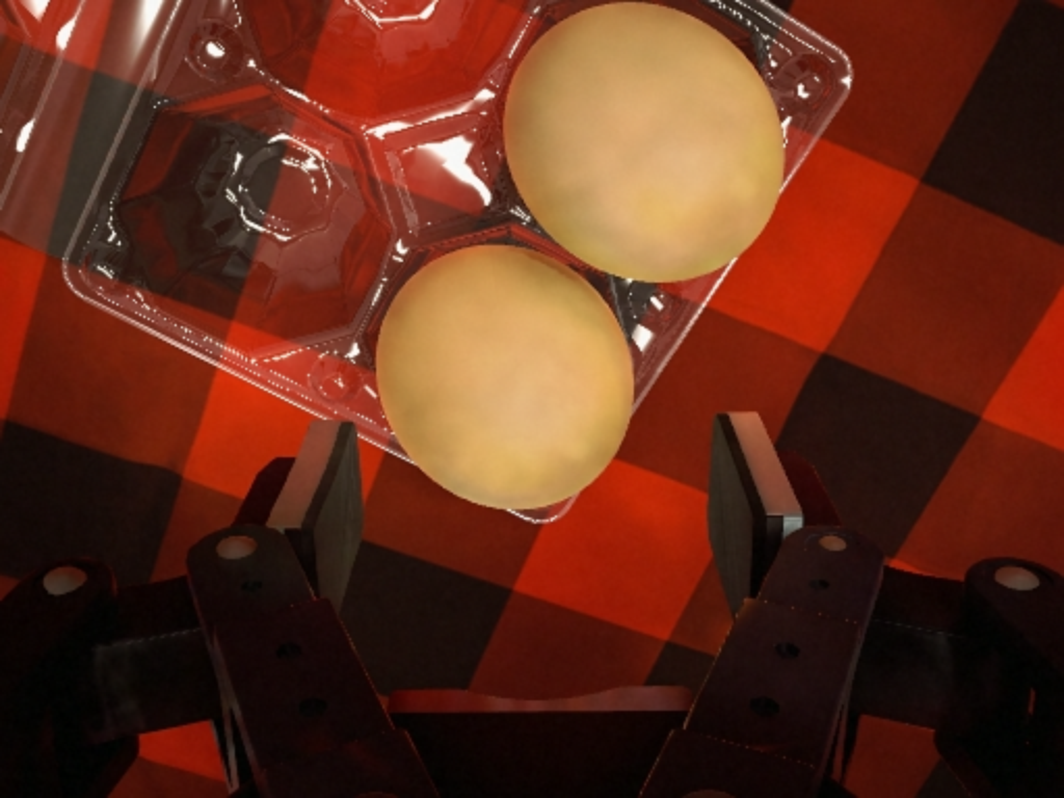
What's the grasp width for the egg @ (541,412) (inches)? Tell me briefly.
Something like 1.7 inches.

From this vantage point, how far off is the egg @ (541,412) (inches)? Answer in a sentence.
The depth is 7.1 inches.

